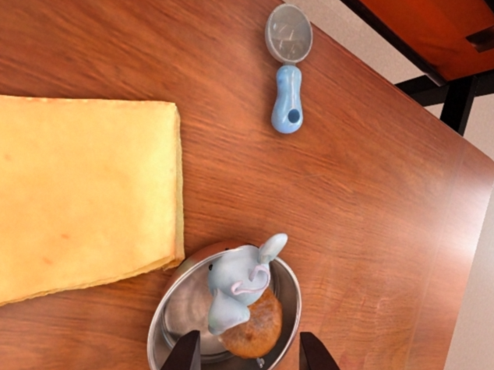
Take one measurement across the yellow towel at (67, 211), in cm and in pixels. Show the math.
Actual size: about 10.3 cm
Edge pixels: (67, 99), (67, 289)
Size in the image = 289 - 99 = 190 px
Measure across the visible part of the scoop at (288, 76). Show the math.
Actual size: about 8.6 cm
Edge pixels: (288, 3), (288, 133)
Size in the image = 133 - 3 = 130 px
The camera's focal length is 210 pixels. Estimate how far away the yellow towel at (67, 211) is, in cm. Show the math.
Depth = focal length * actual size / size in the image = 210 * 10.3 / 190 = 11.4 cm
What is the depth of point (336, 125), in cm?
18.6
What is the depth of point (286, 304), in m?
0.16
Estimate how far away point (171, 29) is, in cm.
13.3
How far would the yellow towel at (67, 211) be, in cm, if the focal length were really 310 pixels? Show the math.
Depth = focal length * actual size / size in the image = 310 * 10.3 / 190 = 16.8 cm
